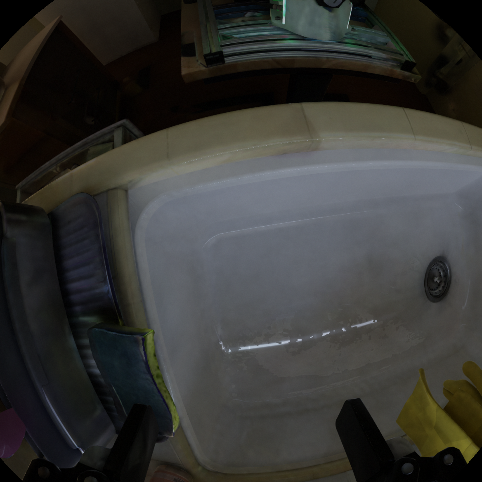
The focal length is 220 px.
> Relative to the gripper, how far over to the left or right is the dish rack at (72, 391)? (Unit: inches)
left by 6.8 in
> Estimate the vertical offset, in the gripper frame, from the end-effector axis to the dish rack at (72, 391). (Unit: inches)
down by 3.2 in
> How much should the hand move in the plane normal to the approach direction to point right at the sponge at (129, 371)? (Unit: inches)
left by 4.0 in, down by 1.8 in
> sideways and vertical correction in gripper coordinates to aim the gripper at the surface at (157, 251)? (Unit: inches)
left by 4.5 in, up by 1.2 in
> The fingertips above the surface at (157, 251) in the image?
no
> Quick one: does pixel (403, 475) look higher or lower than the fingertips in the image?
lower
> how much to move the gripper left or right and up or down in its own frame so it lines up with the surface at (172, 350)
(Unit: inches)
left by 3.7 in, down by 4.0 in
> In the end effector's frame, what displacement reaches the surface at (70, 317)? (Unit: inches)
left by 7.8 in, down by 1.0 in, forward by 4.0 in
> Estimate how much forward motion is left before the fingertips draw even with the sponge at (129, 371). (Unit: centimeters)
approximately 6.0 cm
